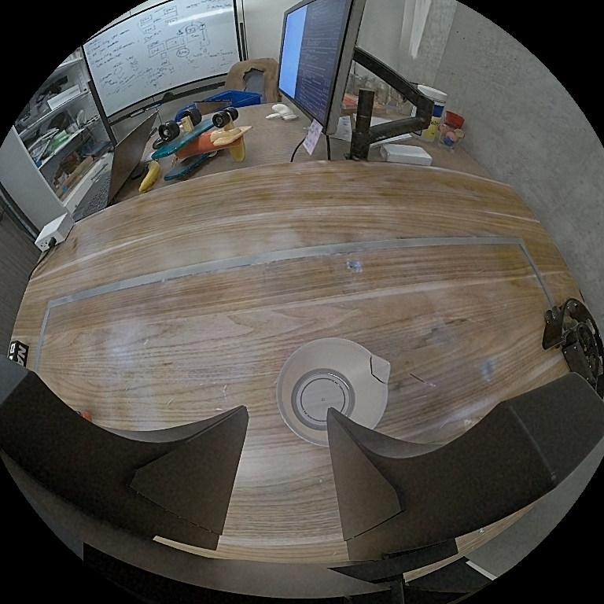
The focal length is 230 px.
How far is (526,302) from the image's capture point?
0.917 ft

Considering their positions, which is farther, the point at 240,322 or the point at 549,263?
the point at 549,263

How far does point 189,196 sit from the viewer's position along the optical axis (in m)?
0.398

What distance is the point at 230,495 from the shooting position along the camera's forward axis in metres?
0.076

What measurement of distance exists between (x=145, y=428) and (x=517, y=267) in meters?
0.656

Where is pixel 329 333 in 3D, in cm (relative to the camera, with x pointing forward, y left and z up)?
(26.6, -3.2, -3.6)

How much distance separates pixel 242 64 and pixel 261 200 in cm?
155.4

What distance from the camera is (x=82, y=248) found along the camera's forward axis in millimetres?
356

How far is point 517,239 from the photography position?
352 millimetres

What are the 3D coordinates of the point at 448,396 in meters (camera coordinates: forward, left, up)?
(0.224, -0.175, -0.113)

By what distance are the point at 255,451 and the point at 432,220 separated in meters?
0.443

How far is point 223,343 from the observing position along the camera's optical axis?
0.857ft

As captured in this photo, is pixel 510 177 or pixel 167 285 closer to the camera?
pixel 167 285

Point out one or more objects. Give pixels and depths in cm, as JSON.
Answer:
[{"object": "toy airplane", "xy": [200, 149], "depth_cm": 48.9}, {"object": "toy banana", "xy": [150, 181], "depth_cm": 48.1}, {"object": "black laptop", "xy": [128, 159], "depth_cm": 46.4}, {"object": "white power outlet box", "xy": [63, 231], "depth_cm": 36.4}]

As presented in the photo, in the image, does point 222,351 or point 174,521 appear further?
point 222,351

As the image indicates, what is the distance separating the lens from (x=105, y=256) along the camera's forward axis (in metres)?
0.336

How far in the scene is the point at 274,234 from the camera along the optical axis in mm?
338

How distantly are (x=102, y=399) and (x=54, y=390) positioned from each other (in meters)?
0.145
